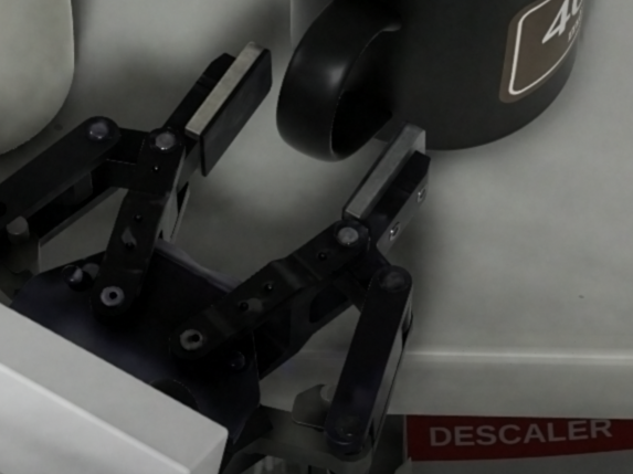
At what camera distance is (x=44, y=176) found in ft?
3.94

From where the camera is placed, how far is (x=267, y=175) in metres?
1.28

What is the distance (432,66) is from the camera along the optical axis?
4.087 ft

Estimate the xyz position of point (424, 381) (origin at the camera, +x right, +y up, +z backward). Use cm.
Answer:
(3.2, -4.2, -126.1)

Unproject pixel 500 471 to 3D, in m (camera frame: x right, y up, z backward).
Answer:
(0.060, -0.077, -1.411)

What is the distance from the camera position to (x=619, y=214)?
127.7 centimetres

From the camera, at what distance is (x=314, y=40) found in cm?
121.1

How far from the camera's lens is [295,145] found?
4.036ft

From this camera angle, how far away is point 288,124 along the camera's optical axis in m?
1.22

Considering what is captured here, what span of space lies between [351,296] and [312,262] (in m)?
0.02

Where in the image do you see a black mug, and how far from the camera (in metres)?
(409, 14), 1.226 metres

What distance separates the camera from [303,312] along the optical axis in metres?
1.19

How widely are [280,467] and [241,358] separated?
0.878 ft
